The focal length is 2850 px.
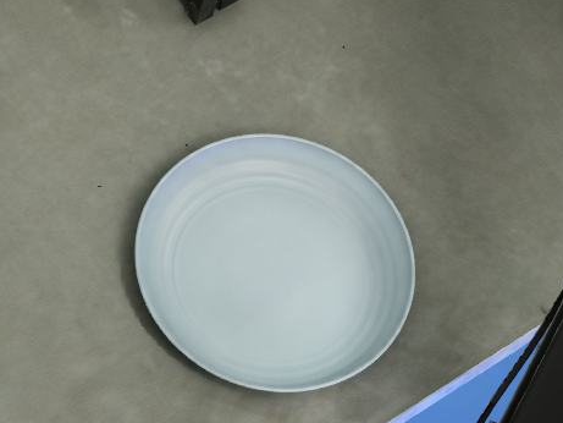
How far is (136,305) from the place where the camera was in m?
1.953

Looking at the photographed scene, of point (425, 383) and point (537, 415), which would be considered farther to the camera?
point (425, 383)

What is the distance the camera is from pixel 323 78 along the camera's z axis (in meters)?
2.057

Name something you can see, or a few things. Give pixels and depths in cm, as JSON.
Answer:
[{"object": "blue plate", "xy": [290, 300], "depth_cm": 197.0}]

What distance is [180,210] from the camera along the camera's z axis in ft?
6.507

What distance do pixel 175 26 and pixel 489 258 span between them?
11.07 inches

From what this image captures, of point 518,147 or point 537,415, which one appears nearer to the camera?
point 537,415

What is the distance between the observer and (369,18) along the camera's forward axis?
2.086 m

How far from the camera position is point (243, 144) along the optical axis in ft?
6.554

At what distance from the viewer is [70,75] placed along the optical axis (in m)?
2.023

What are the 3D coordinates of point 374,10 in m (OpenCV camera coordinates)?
(0.068, -0.147, 2.090)

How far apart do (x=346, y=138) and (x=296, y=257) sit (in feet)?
0.347

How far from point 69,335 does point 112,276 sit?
54 mm

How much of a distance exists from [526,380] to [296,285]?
26.5 centimetres

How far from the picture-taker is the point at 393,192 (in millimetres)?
2026

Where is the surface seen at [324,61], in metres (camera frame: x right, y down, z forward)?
(0.031, -0.108, 2.063)

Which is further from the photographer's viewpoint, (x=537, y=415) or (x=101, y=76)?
(x=101, y=76)

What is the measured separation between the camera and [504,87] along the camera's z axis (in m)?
2.080
